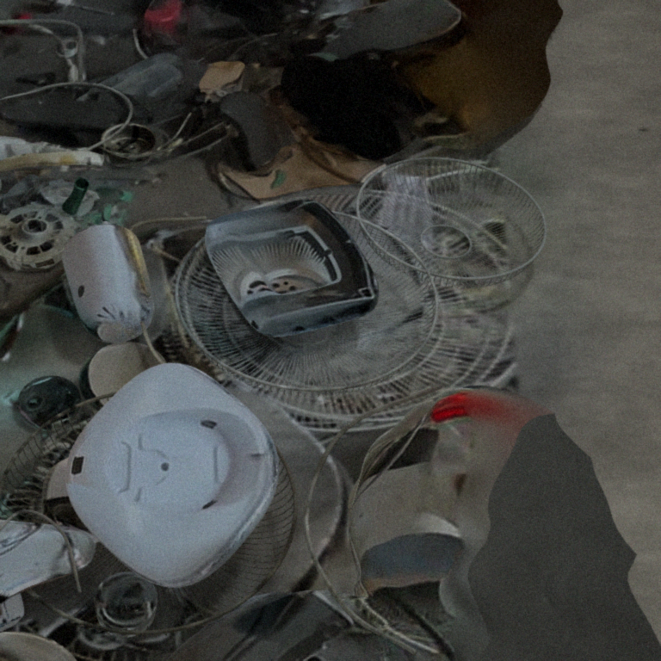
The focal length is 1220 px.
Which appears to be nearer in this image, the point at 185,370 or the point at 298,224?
the point at 185,370

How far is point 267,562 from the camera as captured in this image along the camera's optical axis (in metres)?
1.363

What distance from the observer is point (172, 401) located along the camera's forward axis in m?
1.396

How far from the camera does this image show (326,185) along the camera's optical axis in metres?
1.850

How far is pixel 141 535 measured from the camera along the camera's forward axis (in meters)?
1.260

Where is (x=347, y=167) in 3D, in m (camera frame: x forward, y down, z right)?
(1.870, -0.249, 0.026)

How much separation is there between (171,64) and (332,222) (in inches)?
20.08

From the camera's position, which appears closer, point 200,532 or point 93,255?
point 200,532

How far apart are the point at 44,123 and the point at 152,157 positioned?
182 mm

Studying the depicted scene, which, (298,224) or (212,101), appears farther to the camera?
(212,101)

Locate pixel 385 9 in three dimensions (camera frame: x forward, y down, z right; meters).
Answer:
(2.126, -0.557, 0.095)

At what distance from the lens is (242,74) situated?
2005 mm

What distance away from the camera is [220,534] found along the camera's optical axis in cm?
127.5

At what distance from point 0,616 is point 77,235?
525 mm

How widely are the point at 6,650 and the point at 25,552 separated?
119 mm

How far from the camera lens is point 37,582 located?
125.8 cm

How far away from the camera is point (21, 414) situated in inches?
58.94
